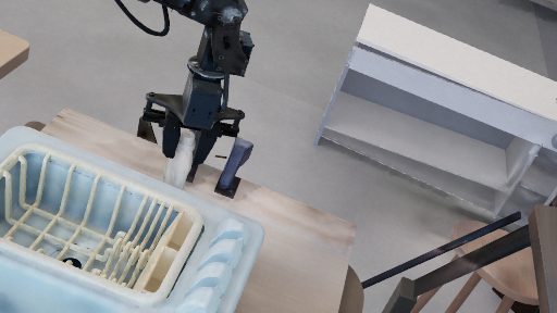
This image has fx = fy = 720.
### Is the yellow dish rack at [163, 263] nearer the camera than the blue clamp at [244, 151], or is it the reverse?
The yellow dish rack.

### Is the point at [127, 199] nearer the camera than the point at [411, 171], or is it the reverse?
The point at [127, 199].

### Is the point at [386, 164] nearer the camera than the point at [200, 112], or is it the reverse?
The point at [200, 112].

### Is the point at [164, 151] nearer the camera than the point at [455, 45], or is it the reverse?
The point at [164, 151].

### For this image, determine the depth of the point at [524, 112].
208.8 cm.

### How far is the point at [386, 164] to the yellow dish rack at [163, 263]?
172.8 cm.

